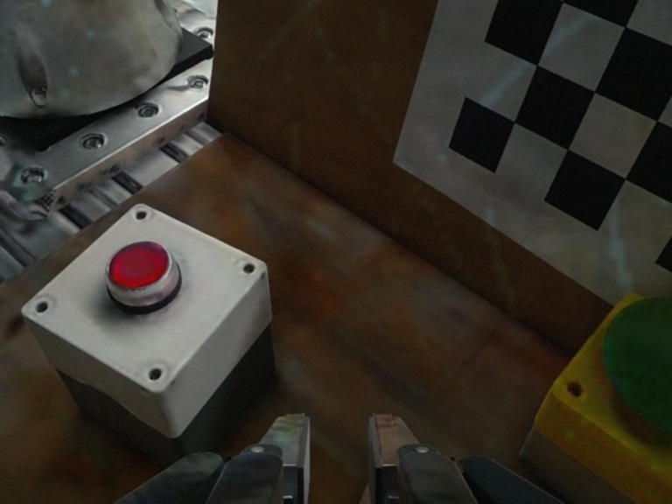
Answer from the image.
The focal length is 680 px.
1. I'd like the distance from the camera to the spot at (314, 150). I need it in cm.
42 centimetres
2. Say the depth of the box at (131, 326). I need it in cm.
27 centimetres
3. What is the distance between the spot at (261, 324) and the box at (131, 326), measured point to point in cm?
6 centimetres
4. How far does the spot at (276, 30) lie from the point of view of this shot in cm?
41 centimetres
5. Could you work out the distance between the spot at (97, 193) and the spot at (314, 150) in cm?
14 centimetres
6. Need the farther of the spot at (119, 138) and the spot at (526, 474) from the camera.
The spot at (119, 138)
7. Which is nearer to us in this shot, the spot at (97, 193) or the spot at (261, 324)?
The spot at (261, 324)
